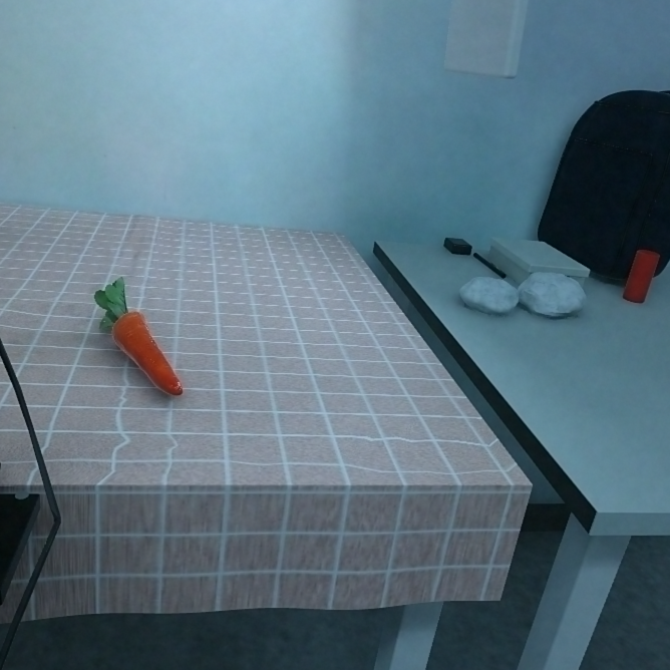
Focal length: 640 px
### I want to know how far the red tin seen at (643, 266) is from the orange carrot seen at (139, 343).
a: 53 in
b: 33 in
b

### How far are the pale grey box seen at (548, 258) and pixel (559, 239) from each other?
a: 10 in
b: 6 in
b

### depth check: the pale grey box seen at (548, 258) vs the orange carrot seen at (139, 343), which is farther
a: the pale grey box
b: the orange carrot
a

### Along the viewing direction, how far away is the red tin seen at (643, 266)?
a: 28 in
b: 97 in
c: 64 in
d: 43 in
d

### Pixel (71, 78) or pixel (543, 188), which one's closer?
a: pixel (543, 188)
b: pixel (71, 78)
b

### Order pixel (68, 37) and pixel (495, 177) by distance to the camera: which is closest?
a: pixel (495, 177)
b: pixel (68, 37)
b

